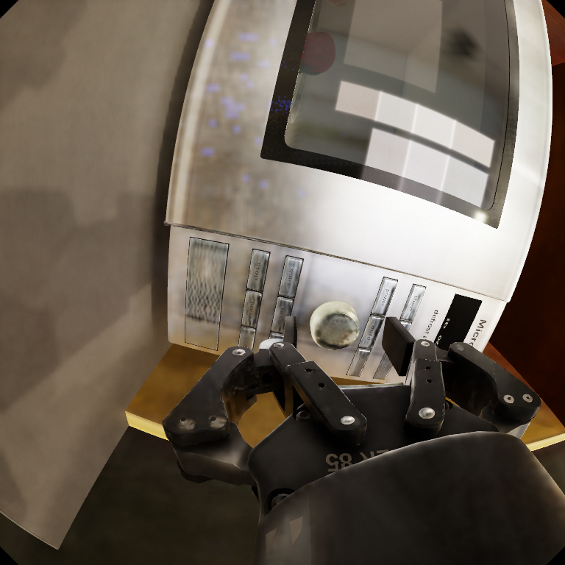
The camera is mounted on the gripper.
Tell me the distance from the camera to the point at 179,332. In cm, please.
Judging by eye, the point at 179,332 is 18.7 cm from the camera.
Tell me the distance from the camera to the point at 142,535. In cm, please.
Judging by eye, the point at 142,535 is 9.6 cm from the camera.
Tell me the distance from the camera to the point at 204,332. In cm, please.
Judging by eye, the point at 204,332 is 18.4 cm from the camera.
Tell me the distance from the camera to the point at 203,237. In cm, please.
Judging by eye, the point at 203,237 is 16.0 cm from the camera.
